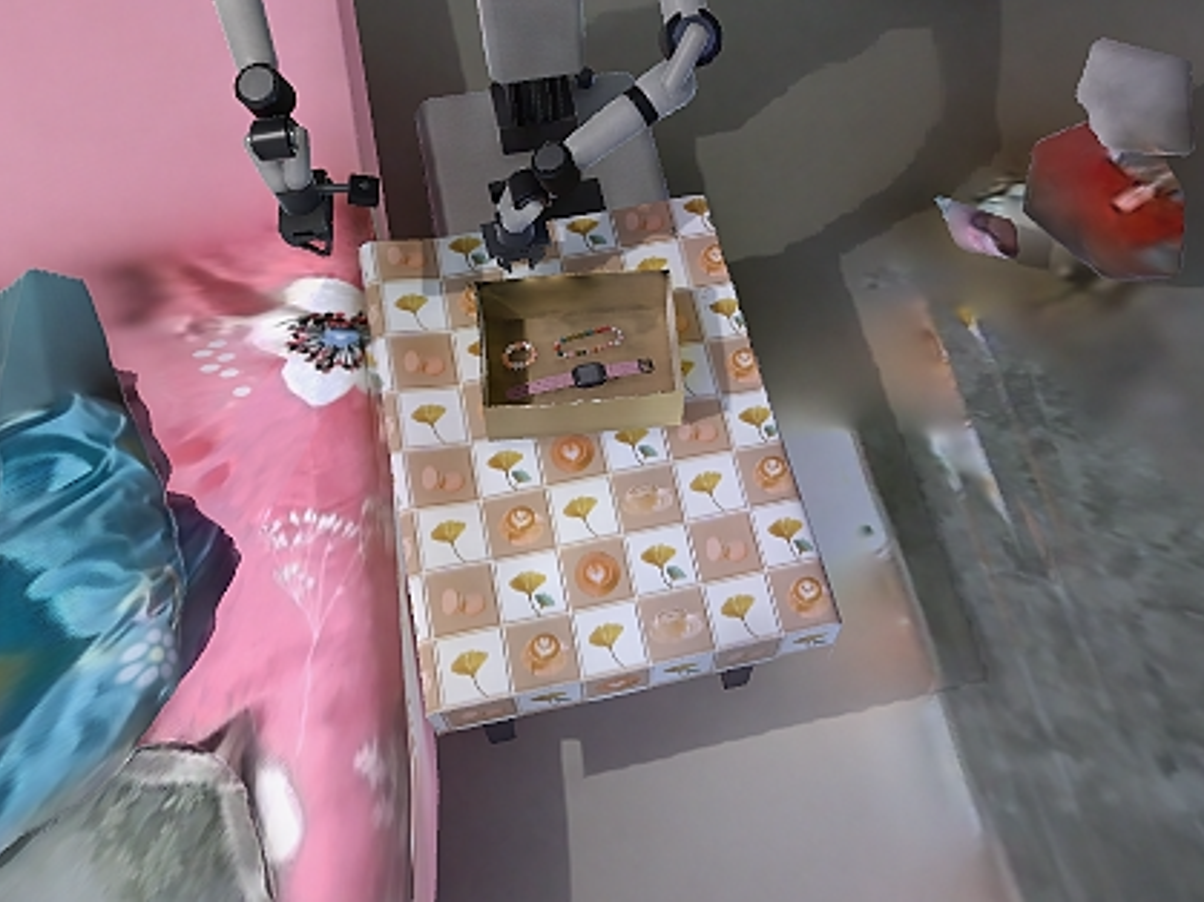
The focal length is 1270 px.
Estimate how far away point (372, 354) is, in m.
2.037
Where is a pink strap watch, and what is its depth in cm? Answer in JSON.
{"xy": [587, 372], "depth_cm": 205.1}
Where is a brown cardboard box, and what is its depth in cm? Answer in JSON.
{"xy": [624, 297], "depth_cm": 209.0}
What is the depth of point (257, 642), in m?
1.773
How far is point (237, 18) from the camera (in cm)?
166.8
